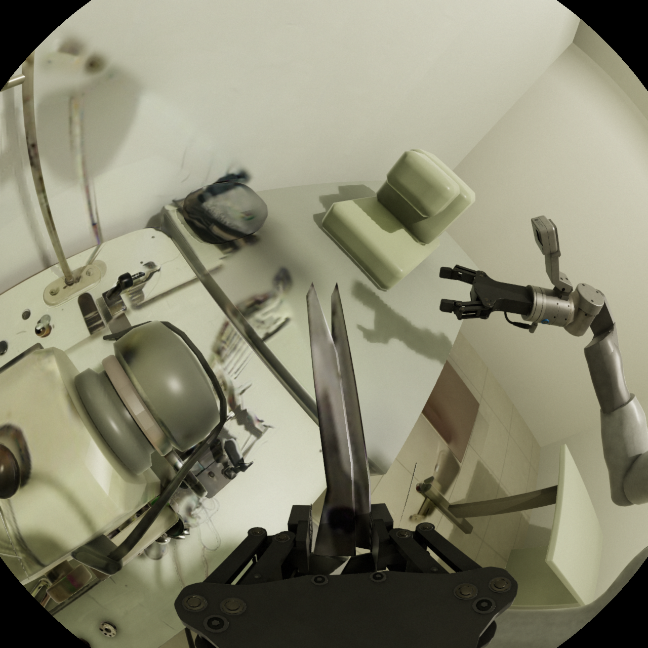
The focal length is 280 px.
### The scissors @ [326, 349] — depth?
13.4 cm

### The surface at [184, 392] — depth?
12.8 cm

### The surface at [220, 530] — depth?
24.1 cm

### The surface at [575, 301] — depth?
29.9 cm

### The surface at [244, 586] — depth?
4.8 cm

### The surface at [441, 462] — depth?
144.8 cm

